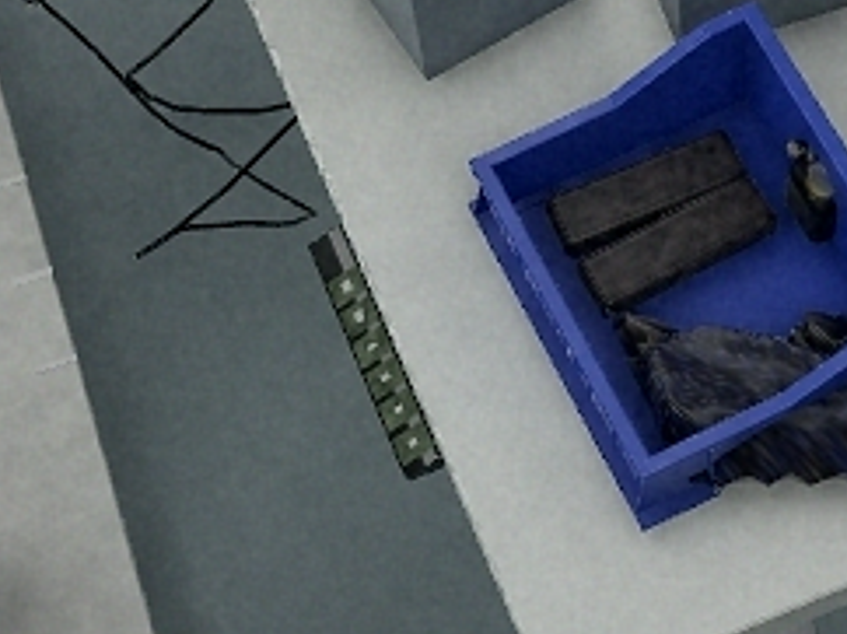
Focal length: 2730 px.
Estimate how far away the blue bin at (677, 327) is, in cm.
122.3
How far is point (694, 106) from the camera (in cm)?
125.9
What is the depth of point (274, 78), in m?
2.15
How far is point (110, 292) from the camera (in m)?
2.07
